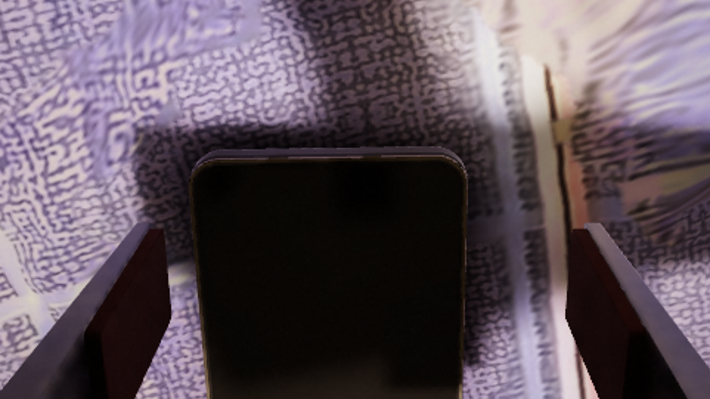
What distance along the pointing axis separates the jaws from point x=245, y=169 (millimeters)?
37
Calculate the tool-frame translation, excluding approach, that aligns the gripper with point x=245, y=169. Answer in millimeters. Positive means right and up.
[-34, 11]
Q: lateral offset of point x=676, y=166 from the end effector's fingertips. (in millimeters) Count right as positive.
85
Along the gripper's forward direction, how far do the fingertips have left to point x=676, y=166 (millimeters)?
43
